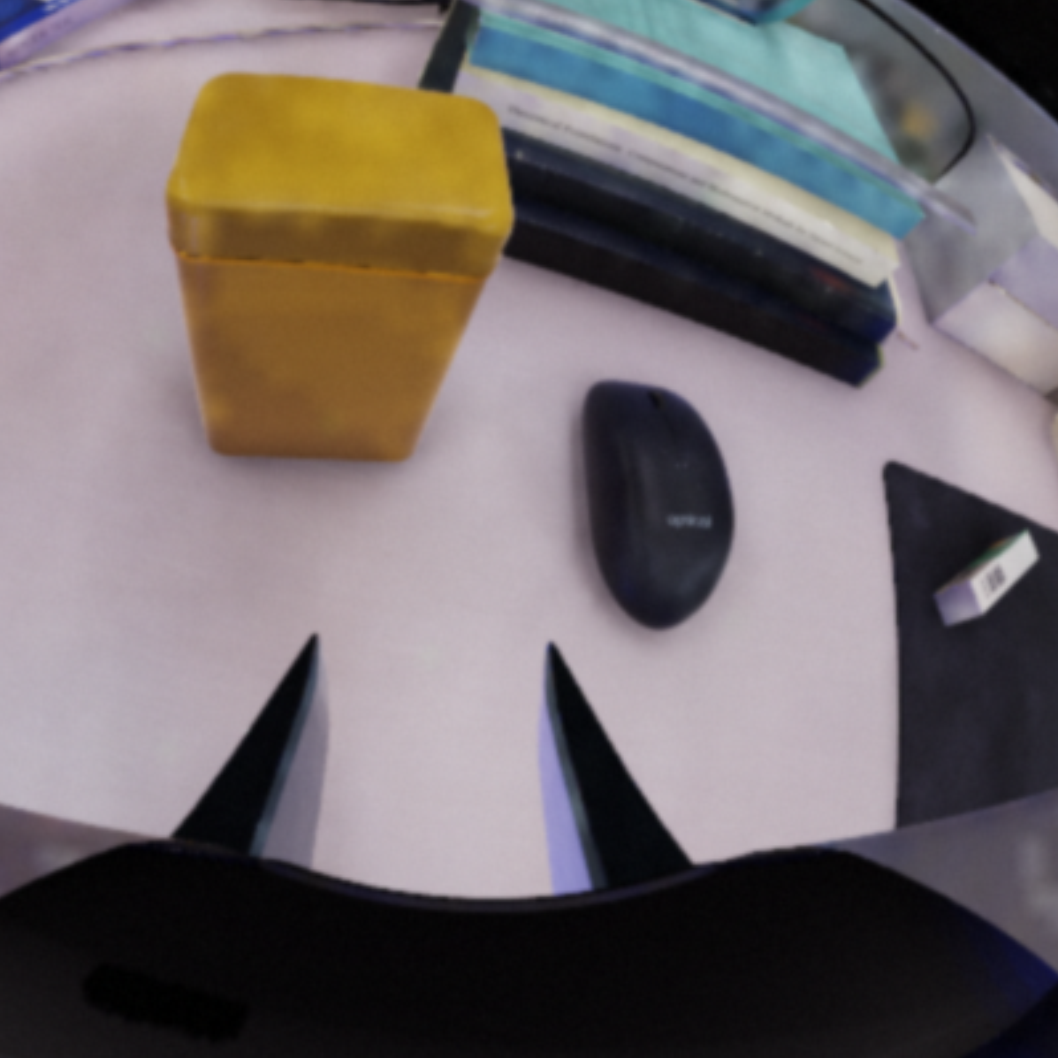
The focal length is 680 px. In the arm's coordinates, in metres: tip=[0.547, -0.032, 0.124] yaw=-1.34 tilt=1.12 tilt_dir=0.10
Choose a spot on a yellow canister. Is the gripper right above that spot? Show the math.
Yellow canister: at (308, 364)
Where the gripper would land: (367, 704)
Error right in the picture ≈ -0.029 m
Error up in the picture ≈ 0.090 m
Picture right, in the arm's axes = (cos(yaw), sin(yaw)) = (cos(-1.34), sin(-1.34)) = (0.229, -0.973)
Picture up, in the arm's axes = (-sin(yaw), cos(yaw)) = (0.973, 0.229)
Move = error right × picture right + error up × picture up = -0.029 × (0.229, -0.973) + 0.090 × (0.973, 0.229) = (0.081, 0.049) m
New position = tip + move = (0.547, -0.032) + (0.081, 0.049) = (0.628, 0.017) m
Length of the move = √(0.081² + 0.049²) = 0.095 m
Lined up (within 0.02 m)? 0.095 ≥ 0.02, so no
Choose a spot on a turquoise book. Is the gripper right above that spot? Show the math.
Turquoise book: at (595, 72)
Where the gripper would land: (367, 704)
Error right in the picture ≈ 0.070 m
Error up in the picture ≈ 0.247 m
Picture right, in the arm's axes = (cos(yaw), sin(yaw)) = (cos(-1.34), sin(-1.34)) = (0.229, -0.973)
Picture up, in the arm's axes = (-sin(yaw), cos(yaw)) = (0.973, 0.229)
Move = error right × picture right + error up × picture up = 0.070 × (0.229, -0.973) + 0.247 × (0.973, 0.229) = (0.256, -0.012) m
New position = tip + move = (0.547, -0.032) + (0.256, -0.012) = (0.803, -0.044) m
Length of the move = √(0.256² + (-0.012)²) = 0.256 m
Lined up (within 0.02 m)? 0.256 ≥ 0.02, so no
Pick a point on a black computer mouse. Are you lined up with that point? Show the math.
Black computer mouse: at (650, 544)
Where the gripper would land: (367, 704)
Error right in the picture ≈ 0.096 m
Error up in the picture ≈ 0.055 m
Picture right, in the arm's axes = (cos(yaw), sin(yaw)) = (cos(-1.34), sin(-1.34)) = (0.229, -0.973)
Picture up, in the arm's axes = (-sin(yaw), cos(yaw)) = (0.973, 0.229)
Move = error right × picture right + error up × picture up = 0.096 × (0.229, -0.973) + 0.055 × (0.973, 0.229) = (0.075, -0.081) m
New position = tip + move = (0.547, -0.032) + (0.075, -0.081) = (0.622, -0.113) m
Length of the move = √(0.075² + (-0.081)²) = 0.110 m
Lined up (within 0.02 m)? 0.110 ≥ 0.02, so no
